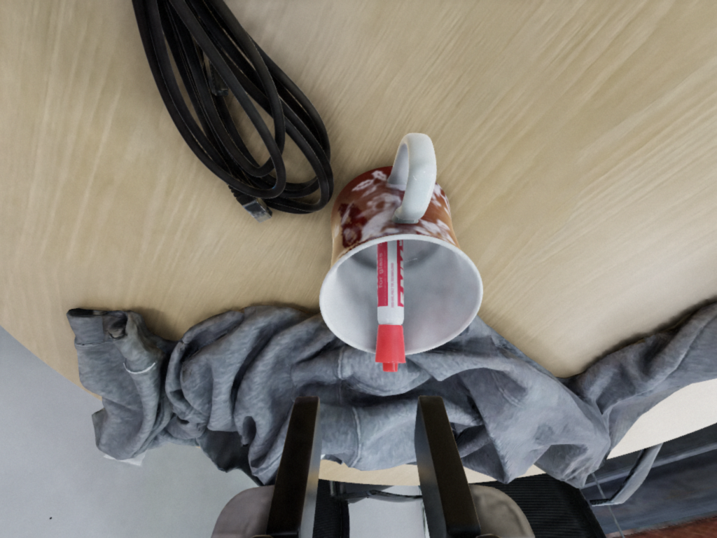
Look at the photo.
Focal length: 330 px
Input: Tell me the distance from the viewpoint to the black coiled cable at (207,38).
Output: The depth is 14.5 cm.
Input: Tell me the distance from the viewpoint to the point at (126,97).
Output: The depth is 20.6 cm.
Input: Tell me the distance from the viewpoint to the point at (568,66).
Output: The depth is 19.4 cm.
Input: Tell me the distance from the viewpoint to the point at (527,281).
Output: The depth is 29.8 cm.
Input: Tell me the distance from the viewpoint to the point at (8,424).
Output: The depth is 101.4 cm.
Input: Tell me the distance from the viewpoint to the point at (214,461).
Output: The depth is 36.2 cm.
